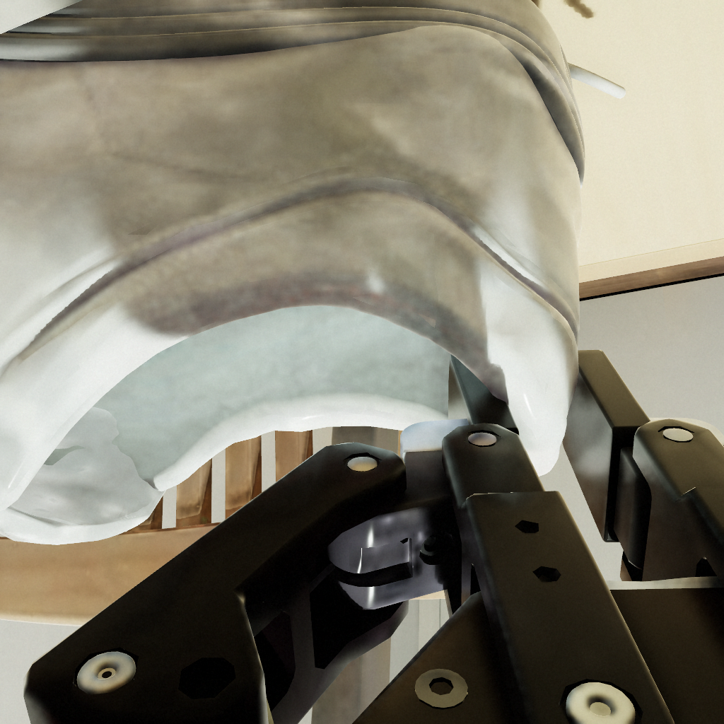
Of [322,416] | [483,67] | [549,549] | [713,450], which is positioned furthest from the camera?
[322,416]

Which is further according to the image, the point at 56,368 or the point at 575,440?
the point at 575,440

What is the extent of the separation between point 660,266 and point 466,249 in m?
0.207

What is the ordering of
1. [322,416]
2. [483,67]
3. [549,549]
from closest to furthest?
1. [549,549]
2. [483,67]
3. [322,416]

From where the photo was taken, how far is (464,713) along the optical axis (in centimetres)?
7.7

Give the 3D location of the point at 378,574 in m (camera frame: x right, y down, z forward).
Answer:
(0.002, 0.031, 0.120)

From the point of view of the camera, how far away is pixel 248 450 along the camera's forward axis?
1.798ft

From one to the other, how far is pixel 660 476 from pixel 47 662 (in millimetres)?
80

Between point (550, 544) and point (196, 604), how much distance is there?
0.128 feet

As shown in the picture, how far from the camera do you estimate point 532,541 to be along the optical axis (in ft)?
0.297

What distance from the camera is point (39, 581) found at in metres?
0.608

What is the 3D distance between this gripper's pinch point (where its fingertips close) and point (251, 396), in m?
0.064

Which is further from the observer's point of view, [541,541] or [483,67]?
[483,67]

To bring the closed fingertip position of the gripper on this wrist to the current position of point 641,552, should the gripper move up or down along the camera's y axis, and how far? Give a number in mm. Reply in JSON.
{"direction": "down", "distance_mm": 22}

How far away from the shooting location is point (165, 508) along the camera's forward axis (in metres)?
1.188

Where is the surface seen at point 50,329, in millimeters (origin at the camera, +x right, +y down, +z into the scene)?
(-51, -5, 135)

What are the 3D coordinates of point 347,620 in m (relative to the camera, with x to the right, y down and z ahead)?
(-0.002, 0.038, 0.120)

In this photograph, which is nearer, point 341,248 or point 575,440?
point 341,248

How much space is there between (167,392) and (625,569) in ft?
0.404

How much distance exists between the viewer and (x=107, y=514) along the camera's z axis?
162 mm

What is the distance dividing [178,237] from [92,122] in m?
0.032

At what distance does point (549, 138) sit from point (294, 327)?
0.088m

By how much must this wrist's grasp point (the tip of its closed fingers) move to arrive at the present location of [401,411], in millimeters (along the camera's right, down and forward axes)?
(-24, 5, 24)

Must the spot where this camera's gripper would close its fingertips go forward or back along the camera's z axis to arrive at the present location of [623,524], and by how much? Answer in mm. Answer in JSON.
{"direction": "back", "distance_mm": 38}

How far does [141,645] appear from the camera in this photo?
0.083 meters

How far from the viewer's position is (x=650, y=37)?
0.216 meters

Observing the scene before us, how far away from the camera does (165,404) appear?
0.667ft
